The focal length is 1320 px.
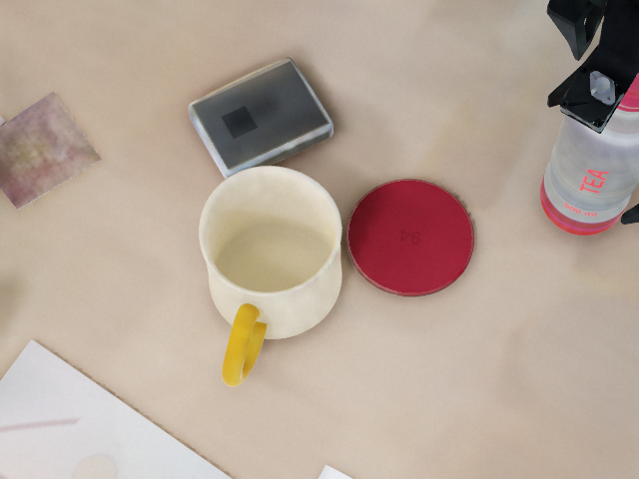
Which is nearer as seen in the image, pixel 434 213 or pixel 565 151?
pixel 565 151

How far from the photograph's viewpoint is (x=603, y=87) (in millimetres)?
676

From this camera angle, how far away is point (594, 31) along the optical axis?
81.8 cm

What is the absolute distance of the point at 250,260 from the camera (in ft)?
3.165

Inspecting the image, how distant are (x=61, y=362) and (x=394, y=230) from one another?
0.259m

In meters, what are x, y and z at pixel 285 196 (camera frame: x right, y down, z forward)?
(-0.024, -0.031, 0.931)

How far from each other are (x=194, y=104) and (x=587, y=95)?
0.390 meters

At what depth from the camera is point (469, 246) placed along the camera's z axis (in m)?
0.970

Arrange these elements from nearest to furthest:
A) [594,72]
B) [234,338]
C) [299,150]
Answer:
[594,72], [234,338], [299,150]

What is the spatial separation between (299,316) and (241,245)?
8.7 centimetres

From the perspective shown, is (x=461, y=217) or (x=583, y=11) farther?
(x=461, y=217)

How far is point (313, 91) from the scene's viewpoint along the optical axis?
1.008 metres

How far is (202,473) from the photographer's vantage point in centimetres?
90.1

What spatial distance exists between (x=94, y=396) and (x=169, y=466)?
0.074m

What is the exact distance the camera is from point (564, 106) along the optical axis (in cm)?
69.5

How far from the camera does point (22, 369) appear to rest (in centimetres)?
93.0

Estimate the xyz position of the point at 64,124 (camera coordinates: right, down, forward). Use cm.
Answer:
(-19.5, -8.8, 101.3)
